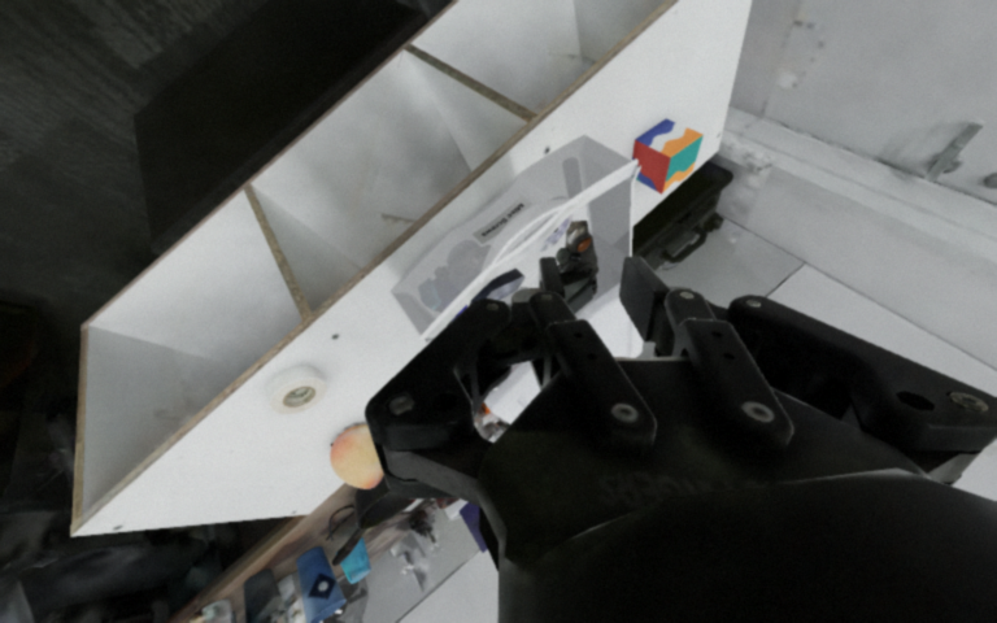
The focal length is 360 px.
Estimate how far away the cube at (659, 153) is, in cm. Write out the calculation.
True span ≈ 8.8 cm
Edges: (633, 143), (693, 168)
Apparent span = √((693 − 633)² + (168 − 143)²) = 65 px
Depth = focal length × true span ÷ apparent span = 360 × 8.8 ÷ 65 = 48.7 cm
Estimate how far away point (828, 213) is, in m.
1.102
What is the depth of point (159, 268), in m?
0.512
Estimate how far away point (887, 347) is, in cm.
111.0
